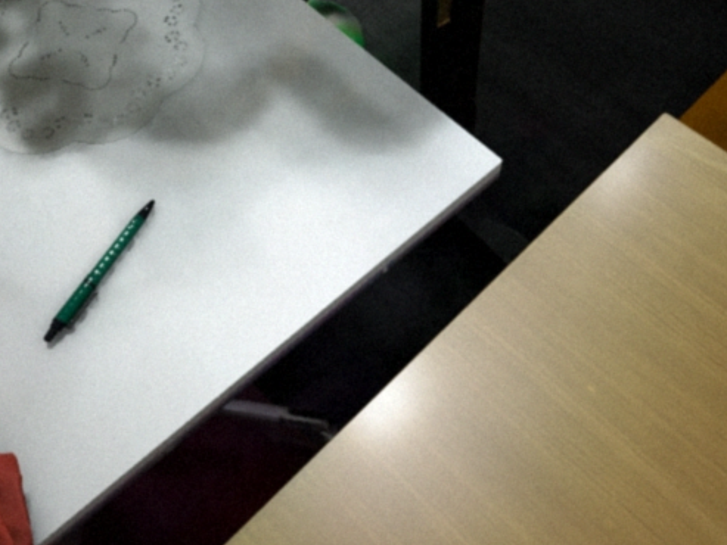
[INFO] the green pen at column 59, row 320 depth (from camera): 0.664 meters
[INFO] range to the spot at column 679, row 483: 0.602 meters
[INFO] depth of the white paper doily at column 149, row 36: 0.809 meters
[INFO] camera-nearest of the spot at column 189, row 298 and the spot at column 693, row 11: the spot at column 189, row 298
